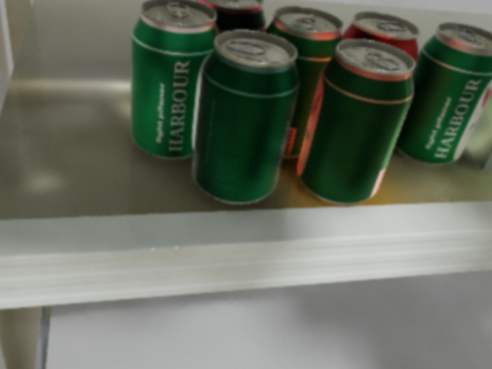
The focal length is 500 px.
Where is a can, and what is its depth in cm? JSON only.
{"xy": [223, 148], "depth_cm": 33.7}
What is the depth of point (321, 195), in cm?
38.1
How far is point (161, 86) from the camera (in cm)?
36.0
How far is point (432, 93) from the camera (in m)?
0.415
